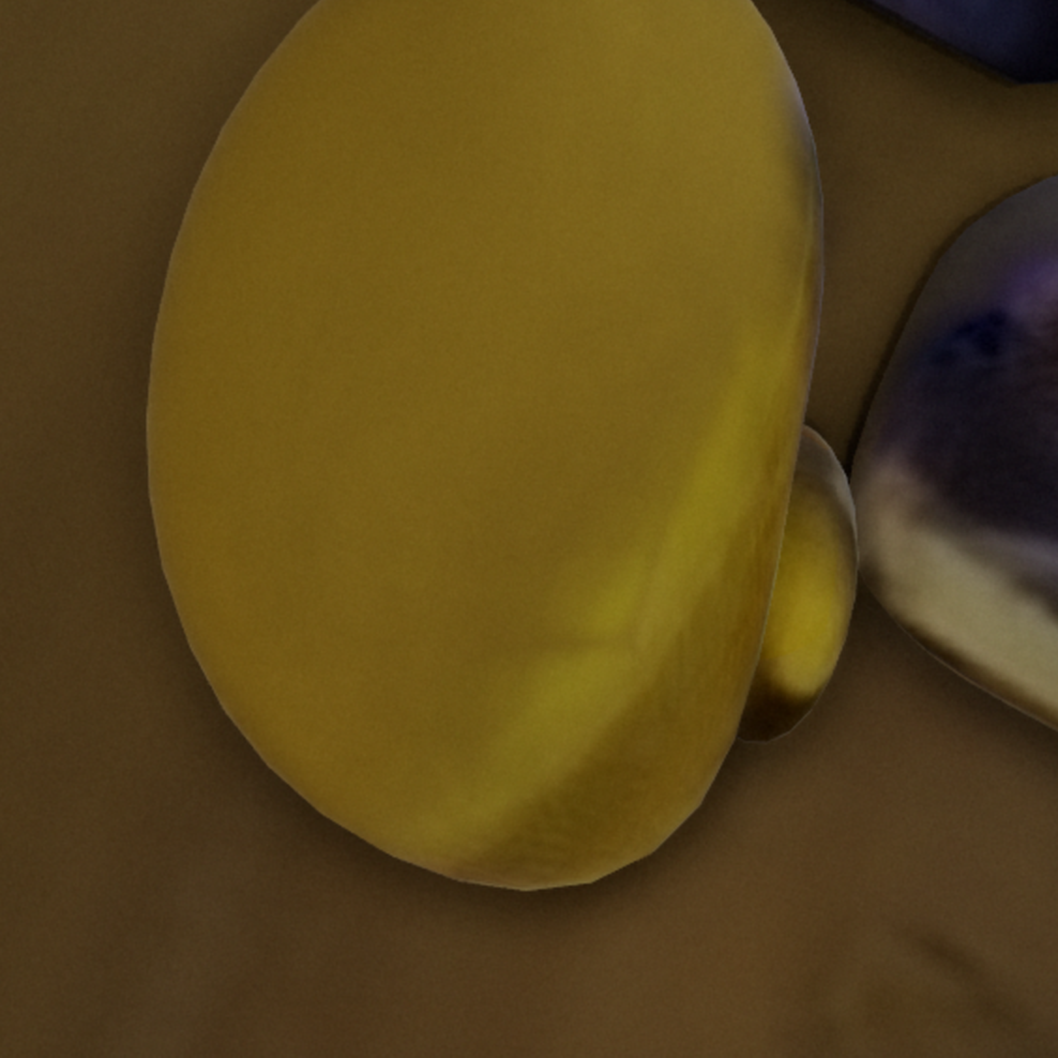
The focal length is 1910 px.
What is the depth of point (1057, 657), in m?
0.25
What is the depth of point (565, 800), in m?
0.23
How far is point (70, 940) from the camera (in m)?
0.25
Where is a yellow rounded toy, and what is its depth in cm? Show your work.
Location: (537, 269)
Edge pixels: (146, 433), (813, 364)
Apparent size = sqrt((813 - 146)^2 + (433 - 364)^2) = 671 px
Real size ≈ 8.3 cm
Depth = focal length * real size / apparent size = 1910 * 8.3 / 671 = 23.6 cm
